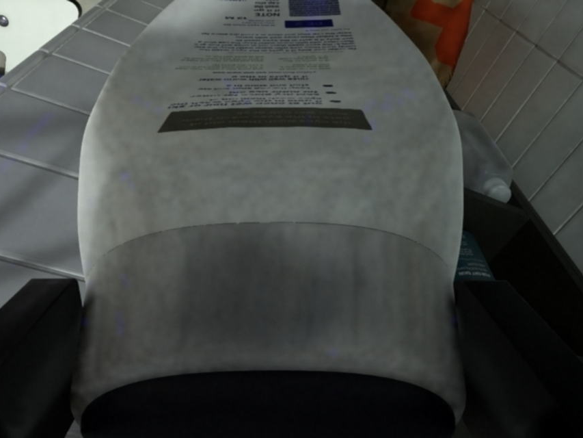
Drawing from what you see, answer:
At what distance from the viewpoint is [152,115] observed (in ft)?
0.376

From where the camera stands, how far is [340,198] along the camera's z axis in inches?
3.21

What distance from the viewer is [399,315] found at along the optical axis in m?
0.067

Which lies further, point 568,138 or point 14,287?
point 568,138

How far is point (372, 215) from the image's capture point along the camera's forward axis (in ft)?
0.264

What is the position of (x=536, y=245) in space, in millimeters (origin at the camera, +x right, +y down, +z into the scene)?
(297, 32, 588)

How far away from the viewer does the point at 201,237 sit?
7.5 cm

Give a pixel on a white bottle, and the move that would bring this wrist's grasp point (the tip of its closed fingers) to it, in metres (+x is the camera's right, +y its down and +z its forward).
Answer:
(271, 143), offset (0.000, -0.032, 0.006)

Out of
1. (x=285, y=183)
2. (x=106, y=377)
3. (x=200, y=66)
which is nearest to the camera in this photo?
(x=106, y=377)

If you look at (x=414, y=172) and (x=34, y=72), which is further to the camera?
(x=34, y=72)

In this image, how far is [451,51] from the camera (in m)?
0.808

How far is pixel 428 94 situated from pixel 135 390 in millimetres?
113

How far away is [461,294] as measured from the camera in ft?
0.255

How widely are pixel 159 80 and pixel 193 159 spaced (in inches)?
2.75

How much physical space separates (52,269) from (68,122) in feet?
0.439

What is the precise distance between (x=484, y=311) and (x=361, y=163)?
0.110 feet

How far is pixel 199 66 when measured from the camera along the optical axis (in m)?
0.158

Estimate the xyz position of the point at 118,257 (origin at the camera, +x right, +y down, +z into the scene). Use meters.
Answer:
(-0.028, 0.006, 0.077)
